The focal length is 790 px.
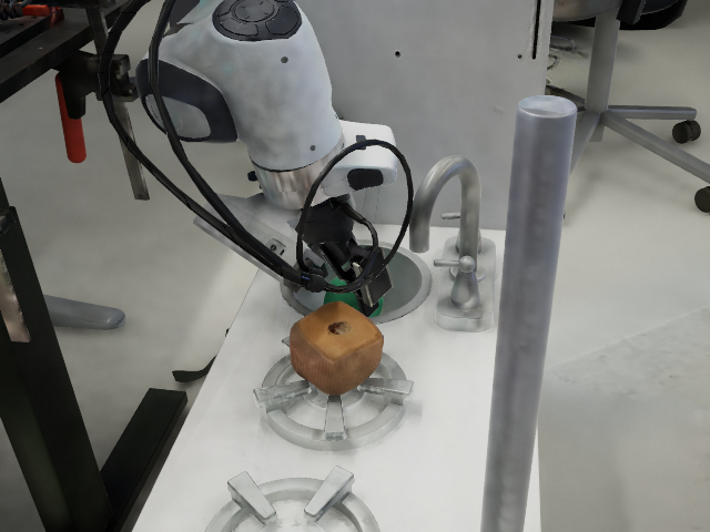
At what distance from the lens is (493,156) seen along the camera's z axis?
2.937 ft

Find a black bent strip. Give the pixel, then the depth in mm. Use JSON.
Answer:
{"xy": [192, 377], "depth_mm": 1413}

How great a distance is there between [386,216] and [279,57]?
1.226ft

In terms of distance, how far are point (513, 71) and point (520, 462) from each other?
52.0 cm

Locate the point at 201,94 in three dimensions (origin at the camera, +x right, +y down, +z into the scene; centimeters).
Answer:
(-12.7, -14.1, 65.5)

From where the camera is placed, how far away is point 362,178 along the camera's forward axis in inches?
28.04

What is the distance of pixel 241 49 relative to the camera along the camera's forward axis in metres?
0.611

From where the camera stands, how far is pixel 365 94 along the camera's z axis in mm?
880

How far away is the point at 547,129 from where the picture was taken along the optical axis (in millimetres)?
330

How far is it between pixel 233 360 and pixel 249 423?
0.089 m

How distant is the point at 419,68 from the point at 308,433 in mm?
416

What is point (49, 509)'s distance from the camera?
3.335ft

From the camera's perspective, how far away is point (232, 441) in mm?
671

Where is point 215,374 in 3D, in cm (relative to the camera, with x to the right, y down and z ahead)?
(-13.1, 10.1, 74.5)

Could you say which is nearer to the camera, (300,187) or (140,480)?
(300,187)

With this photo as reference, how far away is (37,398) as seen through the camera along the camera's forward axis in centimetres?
92.0

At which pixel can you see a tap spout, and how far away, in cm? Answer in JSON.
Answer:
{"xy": [436, 174], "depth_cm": 72.1}

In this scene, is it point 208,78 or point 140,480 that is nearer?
point 208,78

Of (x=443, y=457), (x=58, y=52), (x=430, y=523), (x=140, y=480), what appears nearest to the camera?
(x=430, y=523)

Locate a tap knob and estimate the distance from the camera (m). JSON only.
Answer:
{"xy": [464, 300], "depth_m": 0.782}
